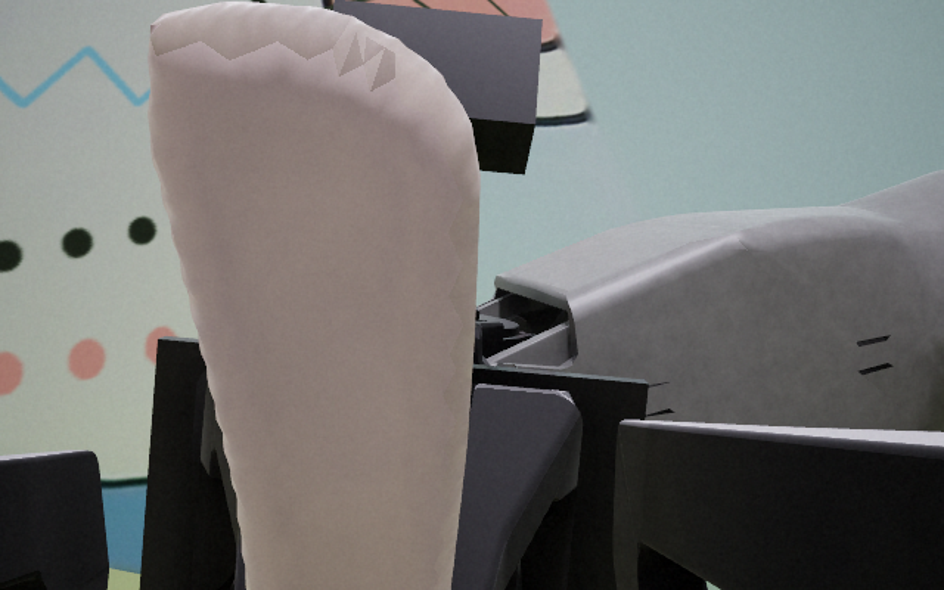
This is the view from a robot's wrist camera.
The gripper is lined up with point (x=608, y=559) once it moves 4 centimeters right and 7 centimeters down.
The lateral correction needed for point (x=559, y=335) is to the right.
Horizontally, point (x=729, y=397) is offset from the gripper to the right.
The forward distance from the fingertips along the gripper's pointing direction to point (x=608, y=559) is 11 centimeters.
